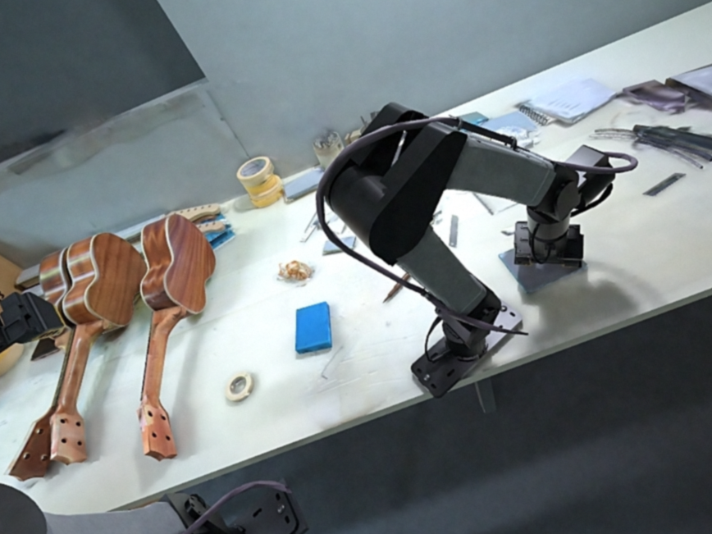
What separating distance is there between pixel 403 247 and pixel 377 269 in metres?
0.11

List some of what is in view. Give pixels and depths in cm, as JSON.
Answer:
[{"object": "ring notebook", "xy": [594, 93], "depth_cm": 89.6}, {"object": "brown ukulele", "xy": [176, 296], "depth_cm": 82.0}, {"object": "purple-brown angular block", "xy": [652, 89], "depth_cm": 84.0}, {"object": "blue sanding block", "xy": [315, 325], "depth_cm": 74.1}]

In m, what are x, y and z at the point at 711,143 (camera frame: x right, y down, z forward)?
(0.692, -0.241, 0.673)

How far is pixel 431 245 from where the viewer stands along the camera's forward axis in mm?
384

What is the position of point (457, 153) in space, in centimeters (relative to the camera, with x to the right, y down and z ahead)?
(8.5, -9.5, 30.3)

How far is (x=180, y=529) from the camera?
0.45 metres

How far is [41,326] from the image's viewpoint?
0.47 metres

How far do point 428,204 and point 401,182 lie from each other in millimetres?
39

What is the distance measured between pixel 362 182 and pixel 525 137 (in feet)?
2.34

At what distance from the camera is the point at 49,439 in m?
0.78

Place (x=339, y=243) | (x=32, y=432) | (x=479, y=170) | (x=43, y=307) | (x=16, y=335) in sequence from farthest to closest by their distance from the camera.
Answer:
1. (x=32, y=432)
2. (x=43, y=307)
3. (x=16, y=335)
4. (x=339, y=243)
5. (x=479, y=170)

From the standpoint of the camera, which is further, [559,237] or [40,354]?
[40,354]

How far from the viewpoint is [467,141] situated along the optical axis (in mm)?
323

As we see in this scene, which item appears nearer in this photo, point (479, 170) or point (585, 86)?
point (479, 170)

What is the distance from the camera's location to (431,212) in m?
0.33

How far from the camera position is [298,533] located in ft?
1.78

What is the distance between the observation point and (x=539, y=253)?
579 mm

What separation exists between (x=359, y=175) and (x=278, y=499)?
0.51 meters
